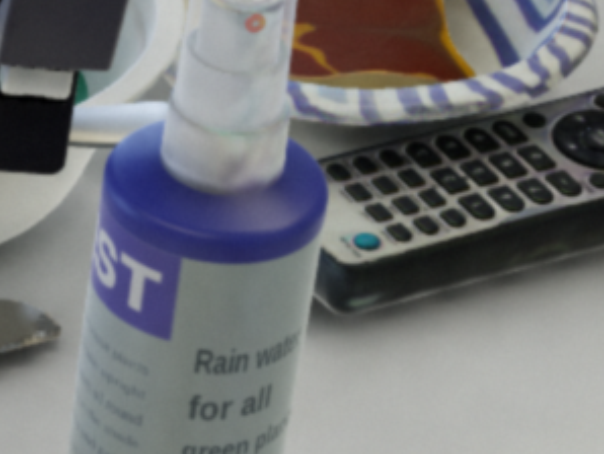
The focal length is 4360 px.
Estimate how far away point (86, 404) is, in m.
1.00
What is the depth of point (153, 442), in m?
0.99
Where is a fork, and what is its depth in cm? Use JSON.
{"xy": [23, 325], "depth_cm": 115.0}
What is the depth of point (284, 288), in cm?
97.7
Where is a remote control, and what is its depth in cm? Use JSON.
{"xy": [536, 185], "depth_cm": 120.9}
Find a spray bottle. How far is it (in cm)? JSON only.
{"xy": [238, 307], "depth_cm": 97.3}
